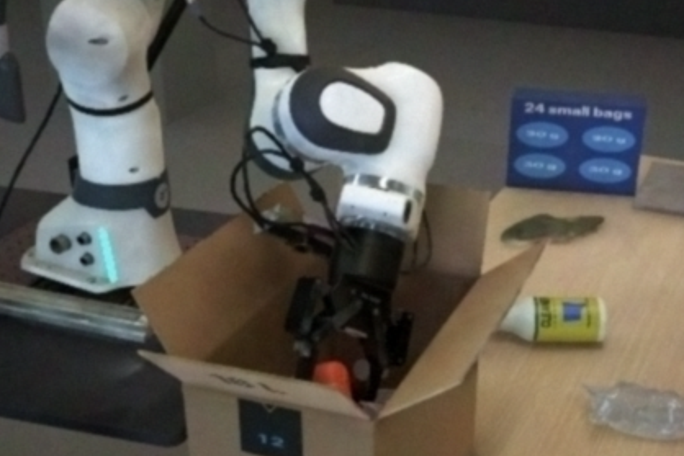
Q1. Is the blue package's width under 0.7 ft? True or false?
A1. false

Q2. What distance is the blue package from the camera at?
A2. Depth: 6.9 ft.

